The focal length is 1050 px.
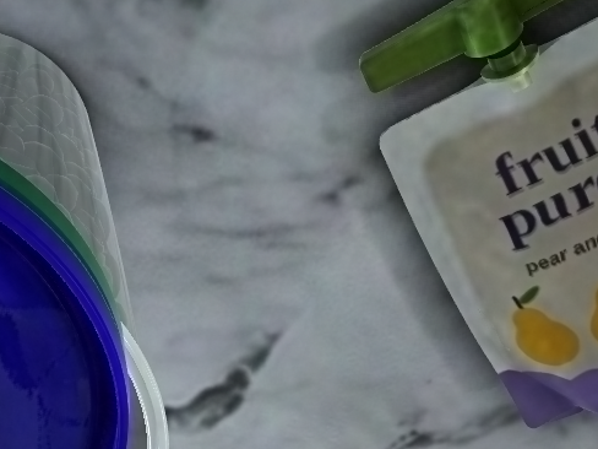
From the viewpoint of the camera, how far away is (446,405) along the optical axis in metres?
0.333

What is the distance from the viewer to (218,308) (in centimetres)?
30.5

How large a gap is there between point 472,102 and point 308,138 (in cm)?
4.3

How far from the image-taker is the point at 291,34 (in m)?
0.267

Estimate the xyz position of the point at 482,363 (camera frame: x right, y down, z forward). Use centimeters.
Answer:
(5.4, 4.2, 32.7)

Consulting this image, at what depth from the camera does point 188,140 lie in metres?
0.278

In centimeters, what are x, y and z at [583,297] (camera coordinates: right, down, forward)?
(7.3, 1.9, 28.5)

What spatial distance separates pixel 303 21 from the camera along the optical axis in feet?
0.873

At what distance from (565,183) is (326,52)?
6.8 cm

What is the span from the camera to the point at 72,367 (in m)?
0.148

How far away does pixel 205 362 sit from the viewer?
31.4 cm

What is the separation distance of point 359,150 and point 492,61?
0.042m

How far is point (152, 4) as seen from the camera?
0.848ft

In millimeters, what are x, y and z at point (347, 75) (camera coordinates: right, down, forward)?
(12, -39, 275)

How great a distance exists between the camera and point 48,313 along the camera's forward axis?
0.469 ft
